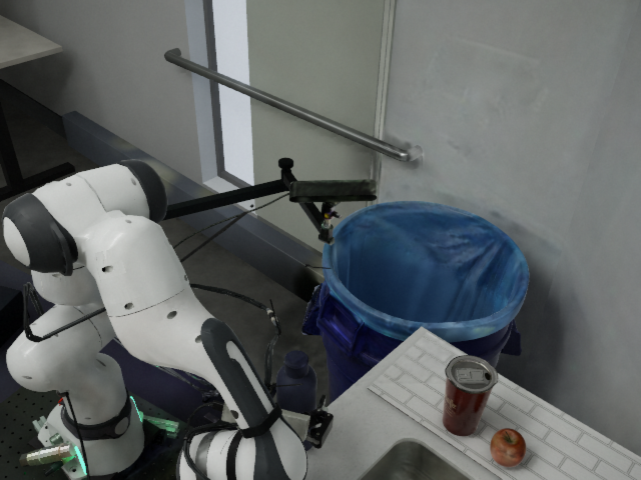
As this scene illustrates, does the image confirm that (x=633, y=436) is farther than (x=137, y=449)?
Yes

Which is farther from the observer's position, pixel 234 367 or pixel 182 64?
pixel 182 64

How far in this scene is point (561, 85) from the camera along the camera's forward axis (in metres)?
1.653

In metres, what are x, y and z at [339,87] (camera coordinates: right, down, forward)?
(0.062, -0.514, 2.185)

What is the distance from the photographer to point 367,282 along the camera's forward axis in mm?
2059

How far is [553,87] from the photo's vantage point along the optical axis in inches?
65.75

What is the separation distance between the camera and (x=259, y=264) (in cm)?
287.4

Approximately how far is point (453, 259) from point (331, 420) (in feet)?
3.381

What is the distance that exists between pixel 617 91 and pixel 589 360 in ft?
2.216

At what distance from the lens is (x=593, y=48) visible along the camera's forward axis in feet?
5.110

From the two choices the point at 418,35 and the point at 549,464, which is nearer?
the point at 549,464

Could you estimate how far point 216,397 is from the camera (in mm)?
1481

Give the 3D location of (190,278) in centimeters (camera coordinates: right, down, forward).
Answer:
(-59.0, 17.5, 295.4)

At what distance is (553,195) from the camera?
1.807m

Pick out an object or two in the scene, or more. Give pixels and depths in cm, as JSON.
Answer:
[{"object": "red apple", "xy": [509, 443], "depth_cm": 117.5}, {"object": "dark red tumbler", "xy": [467, 417], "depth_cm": 120.4}]

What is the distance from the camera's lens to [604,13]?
150.6 centimetres

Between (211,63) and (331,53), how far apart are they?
0.826 meters

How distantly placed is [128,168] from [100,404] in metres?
0.507
